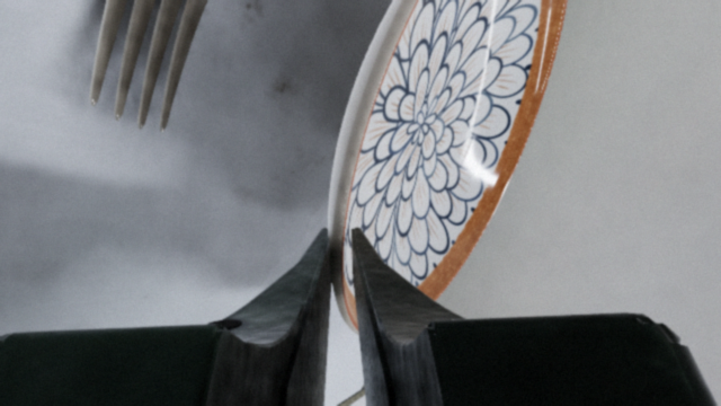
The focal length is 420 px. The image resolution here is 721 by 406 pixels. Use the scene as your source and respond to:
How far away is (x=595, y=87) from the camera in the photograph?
493 millimetres

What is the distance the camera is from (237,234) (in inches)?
7.59

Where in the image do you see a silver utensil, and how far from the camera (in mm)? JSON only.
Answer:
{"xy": [189, 18], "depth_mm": 126}

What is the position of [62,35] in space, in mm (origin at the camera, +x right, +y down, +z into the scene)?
(-74, -42, 105)

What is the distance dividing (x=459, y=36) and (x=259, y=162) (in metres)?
0.109

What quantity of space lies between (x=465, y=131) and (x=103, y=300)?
199mm

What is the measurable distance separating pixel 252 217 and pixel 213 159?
1.65 inches

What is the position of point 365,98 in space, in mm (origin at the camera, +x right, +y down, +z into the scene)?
(1, -27, 108)

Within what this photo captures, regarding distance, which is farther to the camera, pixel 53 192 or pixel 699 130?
pixel 699 130

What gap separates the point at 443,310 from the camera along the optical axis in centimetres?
7.7

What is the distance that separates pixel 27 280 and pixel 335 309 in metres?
0.226

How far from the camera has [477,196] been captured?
0.273m

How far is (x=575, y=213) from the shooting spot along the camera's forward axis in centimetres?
49.1

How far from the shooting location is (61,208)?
123 millimetres

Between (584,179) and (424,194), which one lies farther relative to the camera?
(584,179)

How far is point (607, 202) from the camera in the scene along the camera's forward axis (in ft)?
1.586

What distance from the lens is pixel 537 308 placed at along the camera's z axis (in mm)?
495

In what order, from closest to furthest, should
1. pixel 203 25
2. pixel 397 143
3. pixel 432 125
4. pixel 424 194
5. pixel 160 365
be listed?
pixel 160 365 < pixel 203 25 < pixel 397 143 < pixel 432 125 < pixel 424 194
